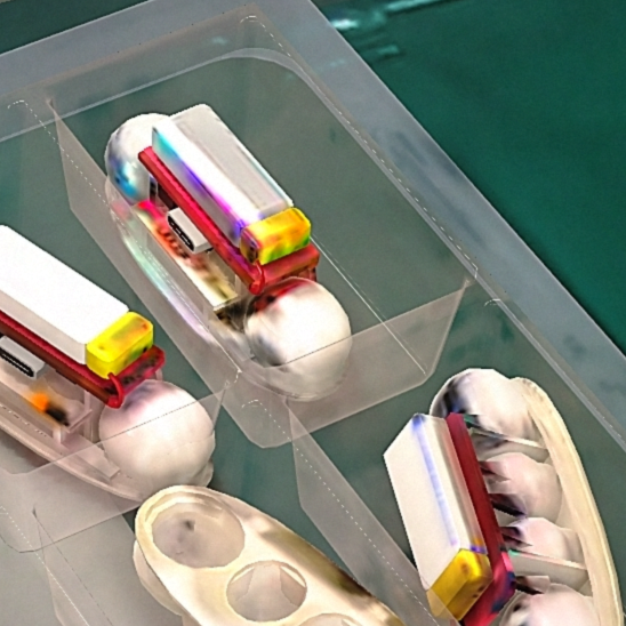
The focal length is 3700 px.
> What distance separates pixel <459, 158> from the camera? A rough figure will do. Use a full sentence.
Relative to the camera, pixel <459, 158> sits at a depth of 61 cm.
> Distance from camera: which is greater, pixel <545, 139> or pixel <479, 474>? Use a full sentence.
Out of pixel <545, 139> and pixel <479, 474>, the one further from the camera is pixel <545, 139>.
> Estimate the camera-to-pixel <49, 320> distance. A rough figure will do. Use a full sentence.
Pixel <49, 320> sits 55 cm from the camera.
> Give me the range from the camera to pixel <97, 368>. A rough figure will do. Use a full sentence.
Looking through the camera, pixel <97, 368> is about 54 cm away.
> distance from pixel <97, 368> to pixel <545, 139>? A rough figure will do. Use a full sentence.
The estimated distance from pixel <545, 139> to pixel <97, 368> is 11 cm.
